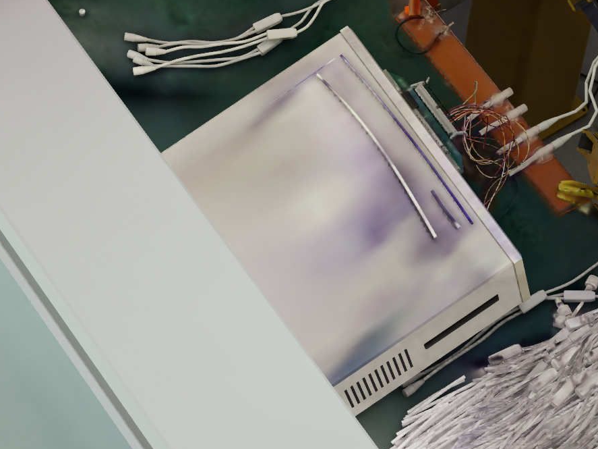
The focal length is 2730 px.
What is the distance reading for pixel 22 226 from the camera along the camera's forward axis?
3460 millimetres

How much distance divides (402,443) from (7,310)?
0.605m

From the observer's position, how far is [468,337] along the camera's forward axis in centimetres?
387.8

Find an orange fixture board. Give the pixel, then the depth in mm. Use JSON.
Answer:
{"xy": [440, 47], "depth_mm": 4169}

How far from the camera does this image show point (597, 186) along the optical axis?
4.893 m

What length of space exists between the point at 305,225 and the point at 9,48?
1.646 ft

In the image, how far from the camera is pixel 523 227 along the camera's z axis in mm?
4036

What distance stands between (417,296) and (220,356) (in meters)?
0.441

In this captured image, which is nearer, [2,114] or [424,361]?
[2,114]

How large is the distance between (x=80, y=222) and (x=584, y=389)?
81.3 centimetres

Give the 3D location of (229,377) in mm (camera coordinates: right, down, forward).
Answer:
(-86, 188, 3372)

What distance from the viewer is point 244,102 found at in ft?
12.704

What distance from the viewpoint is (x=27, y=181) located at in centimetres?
349.0

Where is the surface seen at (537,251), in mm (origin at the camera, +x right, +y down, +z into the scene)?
(351, 40, 4018)

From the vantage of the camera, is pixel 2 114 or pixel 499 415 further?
pixel 499 415

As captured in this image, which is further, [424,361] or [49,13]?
[424,361]

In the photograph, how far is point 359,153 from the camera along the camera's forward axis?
150.37 inches

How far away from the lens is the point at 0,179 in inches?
137.43

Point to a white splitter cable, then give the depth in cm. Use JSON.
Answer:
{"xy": [262, 49], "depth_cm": 414.8}
